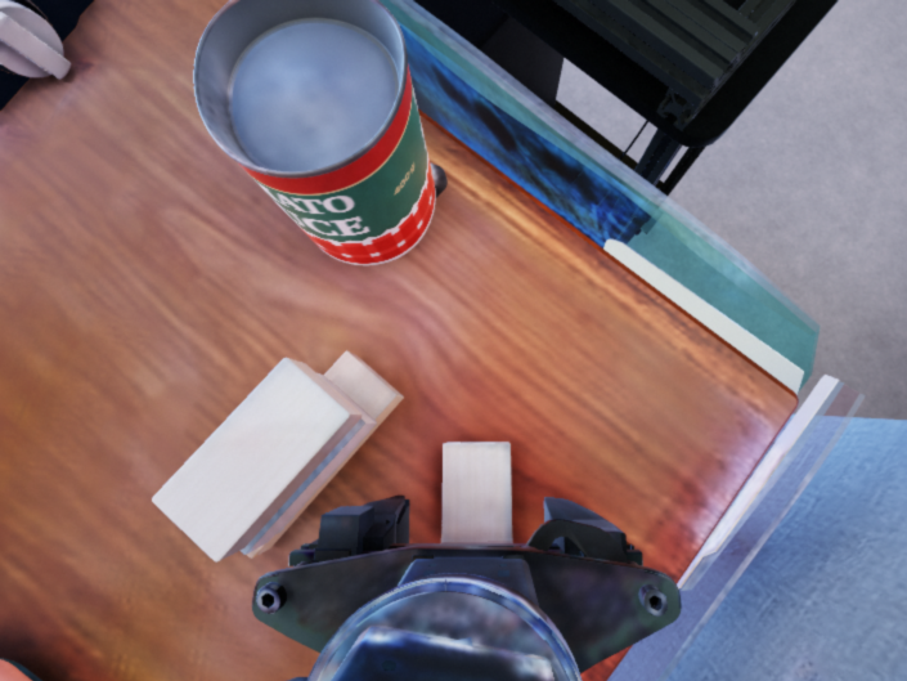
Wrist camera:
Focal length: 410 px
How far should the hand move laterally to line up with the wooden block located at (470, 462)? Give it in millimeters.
left by 4
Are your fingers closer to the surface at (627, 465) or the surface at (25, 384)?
surface at (627, 465)
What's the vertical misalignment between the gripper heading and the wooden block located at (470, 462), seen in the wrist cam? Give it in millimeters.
up by 26
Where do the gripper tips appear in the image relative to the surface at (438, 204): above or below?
below
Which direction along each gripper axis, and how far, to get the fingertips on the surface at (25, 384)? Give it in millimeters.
left by 215, then up by 61, then forward by 23
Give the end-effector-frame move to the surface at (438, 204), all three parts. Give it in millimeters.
left by 21, then up by 153, then forward by 23
